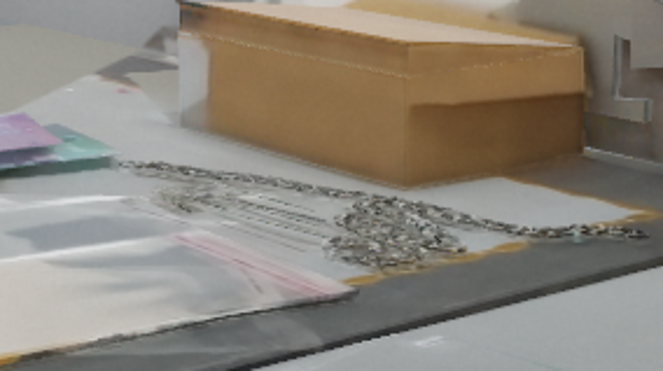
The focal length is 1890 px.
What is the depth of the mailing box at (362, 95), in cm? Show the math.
Actual size ≈ 19.8 cm
Edge pixels: (177, 64), (583, 132)
Size in the image = √((583 − 177)² + (132 − 64)²) = 412 px
Distance = focal length × actual size / size in the image = 1890 × 19.8 / 412 = 90.8 cm
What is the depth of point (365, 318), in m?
0.643
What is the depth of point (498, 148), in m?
0.864
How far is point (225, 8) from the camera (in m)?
0.917
